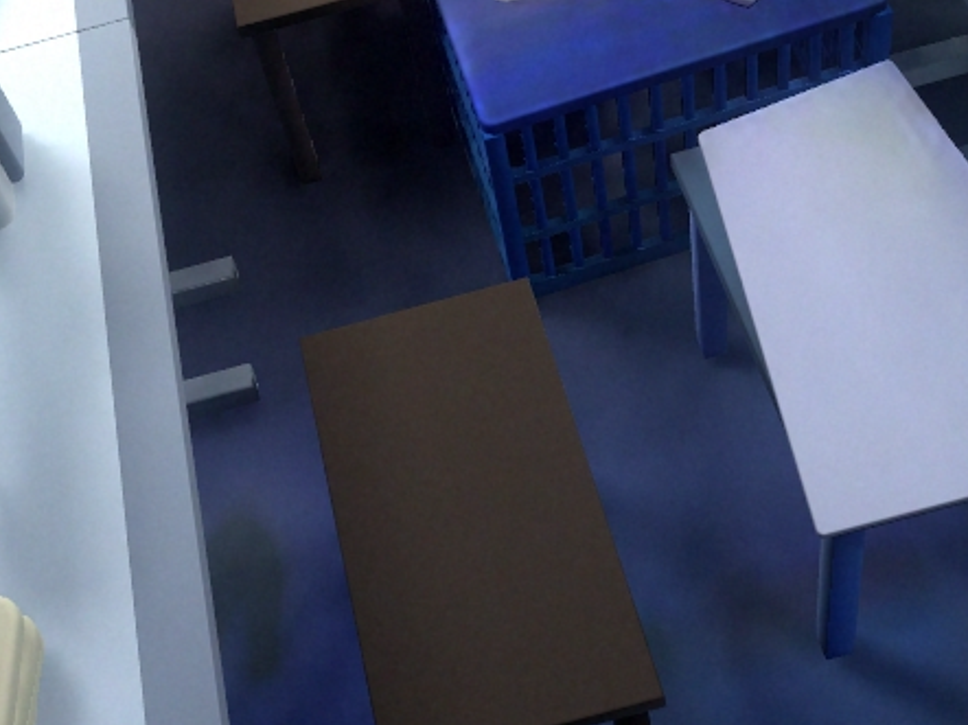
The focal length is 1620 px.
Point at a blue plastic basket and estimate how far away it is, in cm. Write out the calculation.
Position in the image: (607, 40)
Edge pixels: (453, 120), (891, 10)
Size in pixels = sqrt((891 - 453)^2 + (120 - 10)^2) = 452 px
Physical size ≈ 71.2 cm
Distance = focal length * physical size / size in pixels = 1620 * 71.2 / 452 = 255.2 cm
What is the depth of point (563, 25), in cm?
241.9
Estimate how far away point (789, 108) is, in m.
2.233
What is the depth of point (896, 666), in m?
2.155
